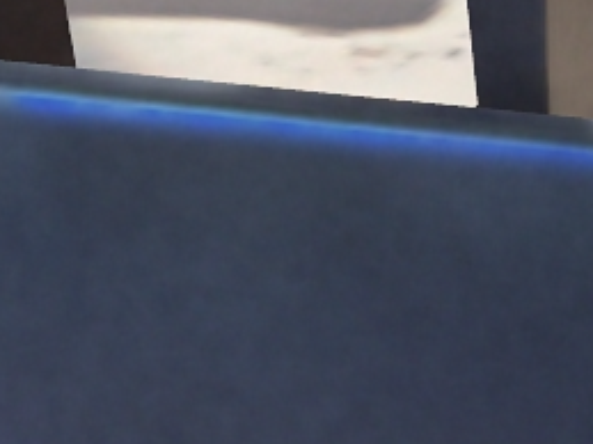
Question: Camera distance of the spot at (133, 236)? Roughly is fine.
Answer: Around 13 inches.

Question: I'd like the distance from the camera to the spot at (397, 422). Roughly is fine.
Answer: Its depth is about 13 inches.

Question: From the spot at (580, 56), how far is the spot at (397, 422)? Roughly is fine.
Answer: I get 2 inches.

